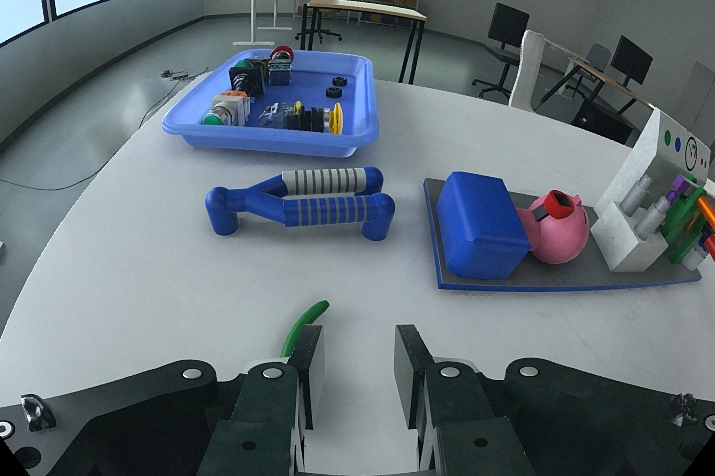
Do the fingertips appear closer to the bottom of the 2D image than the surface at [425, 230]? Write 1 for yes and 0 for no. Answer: 1
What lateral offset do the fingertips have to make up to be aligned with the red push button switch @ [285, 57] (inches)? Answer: Left: 4.2 in
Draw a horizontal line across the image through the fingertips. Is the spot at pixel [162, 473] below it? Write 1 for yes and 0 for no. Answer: 1
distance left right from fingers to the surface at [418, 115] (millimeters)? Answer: Right: 82 mm
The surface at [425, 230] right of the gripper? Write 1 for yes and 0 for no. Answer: 1
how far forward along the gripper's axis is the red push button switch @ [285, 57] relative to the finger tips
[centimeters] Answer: 28.1 cm
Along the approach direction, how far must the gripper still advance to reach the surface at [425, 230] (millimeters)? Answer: 120 mm
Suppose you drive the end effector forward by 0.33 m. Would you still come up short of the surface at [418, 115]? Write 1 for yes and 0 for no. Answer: 0
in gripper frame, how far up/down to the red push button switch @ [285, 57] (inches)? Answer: Up: 11.4 in
